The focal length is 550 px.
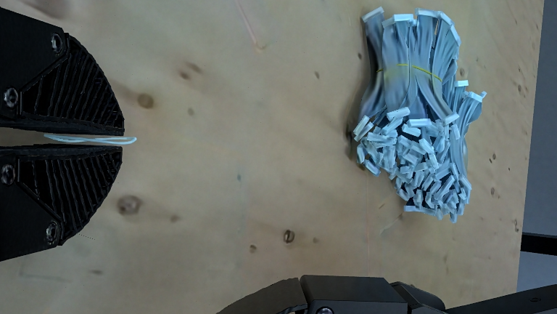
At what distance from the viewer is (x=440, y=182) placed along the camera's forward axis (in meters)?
0.395

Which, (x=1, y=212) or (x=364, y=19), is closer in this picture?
(x=1, y=212)

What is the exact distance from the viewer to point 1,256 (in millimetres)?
125

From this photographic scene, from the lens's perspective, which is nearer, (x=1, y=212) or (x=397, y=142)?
(x=1, y=212)

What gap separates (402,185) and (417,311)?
27.6 cm

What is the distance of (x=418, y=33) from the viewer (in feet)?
1.199

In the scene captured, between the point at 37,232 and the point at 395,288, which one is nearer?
the point at 37,232

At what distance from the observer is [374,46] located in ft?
1.232

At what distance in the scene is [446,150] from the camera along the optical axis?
0.364 m

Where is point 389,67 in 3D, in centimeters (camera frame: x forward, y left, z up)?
(36.1, -7.3, 5.9)

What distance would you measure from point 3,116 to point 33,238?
0.106 ft

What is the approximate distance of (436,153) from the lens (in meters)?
0.369

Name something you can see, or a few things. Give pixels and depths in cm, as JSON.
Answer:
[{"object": "pale blue rubber band", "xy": [111, 142], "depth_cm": 18.7}]

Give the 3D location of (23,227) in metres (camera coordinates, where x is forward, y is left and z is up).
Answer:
(0.133, 0.062, -0.017)

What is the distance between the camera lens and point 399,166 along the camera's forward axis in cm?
41.2

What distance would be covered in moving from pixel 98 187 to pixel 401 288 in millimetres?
103

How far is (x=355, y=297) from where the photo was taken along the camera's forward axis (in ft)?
0.524

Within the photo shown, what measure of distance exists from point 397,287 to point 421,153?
20.2 cm
